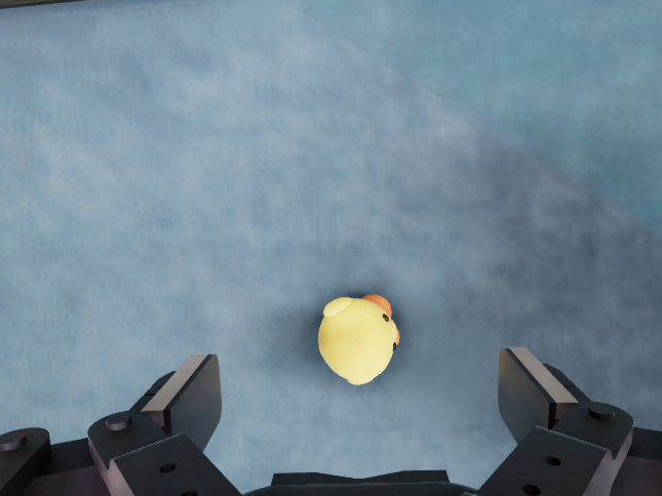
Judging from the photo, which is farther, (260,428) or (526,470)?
(260,428)

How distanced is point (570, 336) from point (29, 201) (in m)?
0.23

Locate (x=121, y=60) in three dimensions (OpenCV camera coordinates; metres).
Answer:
(-0.081, -0.073, 0.189)

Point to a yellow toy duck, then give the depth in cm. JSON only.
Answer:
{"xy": [349, 323], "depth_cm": 17.5}

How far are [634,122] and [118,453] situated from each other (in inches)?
8.03

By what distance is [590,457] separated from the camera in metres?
0.07

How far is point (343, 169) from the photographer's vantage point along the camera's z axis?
0.627ft

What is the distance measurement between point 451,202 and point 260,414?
12.3 cm

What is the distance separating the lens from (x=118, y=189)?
0.647 ft

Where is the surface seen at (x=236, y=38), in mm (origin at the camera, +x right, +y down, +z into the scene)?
(-36, -81, 186)

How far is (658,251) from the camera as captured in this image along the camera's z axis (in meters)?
0.19

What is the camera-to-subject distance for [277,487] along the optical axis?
81mm

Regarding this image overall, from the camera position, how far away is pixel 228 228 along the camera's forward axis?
0.20m

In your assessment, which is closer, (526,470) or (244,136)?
(526,470)

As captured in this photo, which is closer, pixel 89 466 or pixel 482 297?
pixel 89 466

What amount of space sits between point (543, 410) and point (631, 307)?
116 millimetres

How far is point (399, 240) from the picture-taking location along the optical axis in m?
0.19

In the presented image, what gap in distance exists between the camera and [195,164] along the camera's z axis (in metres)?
0.19
